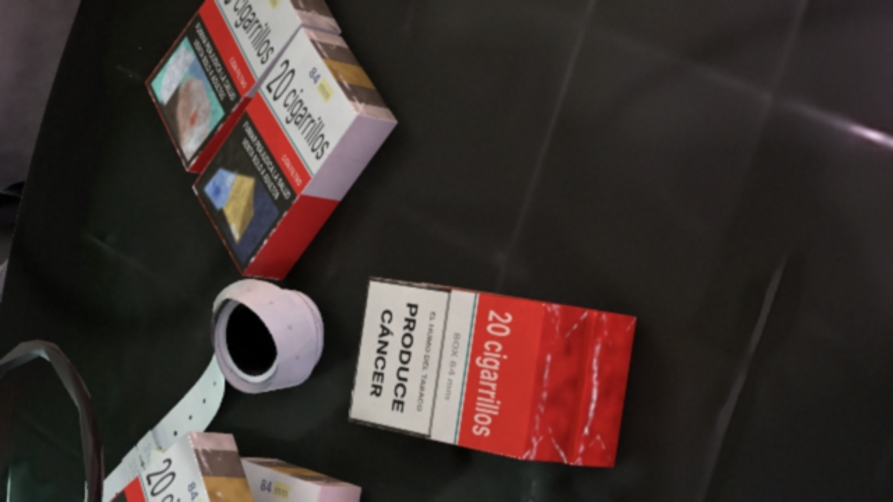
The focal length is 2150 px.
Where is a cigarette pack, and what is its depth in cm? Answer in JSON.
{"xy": [459, 339], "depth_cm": 76.6}
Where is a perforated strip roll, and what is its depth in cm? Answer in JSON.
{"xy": [292, 315], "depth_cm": 86.7}
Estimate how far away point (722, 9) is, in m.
0.76
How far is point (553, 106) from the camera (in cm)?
80.9
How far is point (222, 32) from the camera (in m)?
0.92
